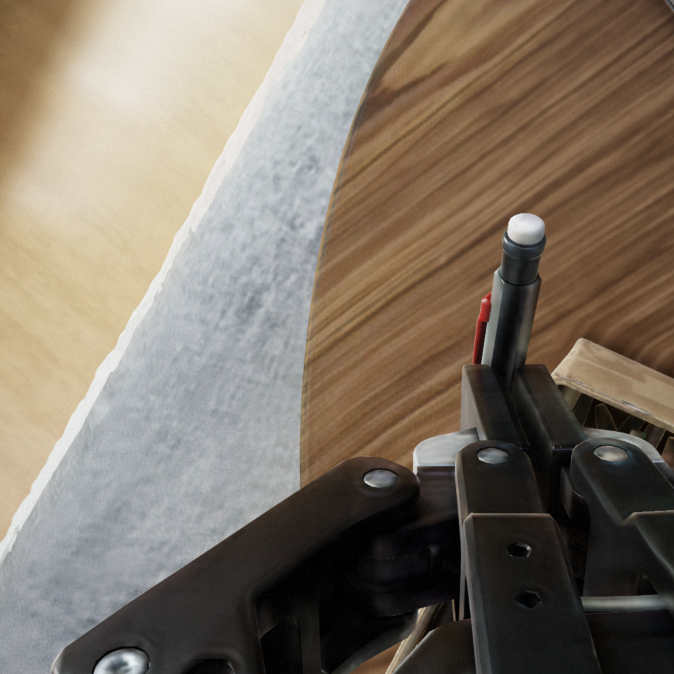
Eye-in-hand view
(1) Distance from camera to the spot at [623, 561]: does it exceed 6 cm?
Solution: Yes
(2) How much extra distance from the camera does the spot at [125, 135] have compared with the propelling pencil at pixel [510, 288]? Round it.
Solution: 138 cm
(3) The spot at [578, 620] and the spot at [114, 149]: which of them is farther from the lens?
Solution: The spot at [114, 149]
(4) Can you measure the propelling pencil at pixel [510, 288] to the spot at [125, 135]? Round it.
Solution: 149 cm
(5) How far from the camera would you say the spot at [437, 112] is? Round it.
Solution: 38 cm
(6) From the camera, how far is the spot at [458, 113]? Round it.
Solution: 38 cm
